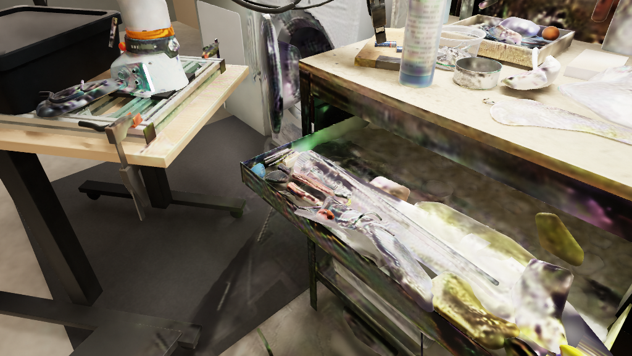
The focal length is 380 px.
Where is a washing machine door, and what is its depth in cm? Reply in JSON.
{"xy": [274, 89], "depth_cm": 152.1}
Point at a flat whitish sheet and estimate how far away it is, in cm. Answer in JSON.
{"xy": [515, 112], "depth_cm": 64.0}
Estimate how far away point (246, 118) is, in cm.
251.7
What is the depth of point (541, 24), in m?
1.012
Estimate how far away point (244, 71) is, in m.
1.311
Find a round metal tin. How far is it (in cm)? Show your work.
Position in the image: (473, 75)
Opposite edges: (455, 69), (499, 77)
Apparent size = √((499 - 455)² + (77 - 69)²) = 45 px
True size ≈ 8.2 cm
Depth = focal length × true size / apparent size = 380 × 8.2 / 45 = 69.2 cm
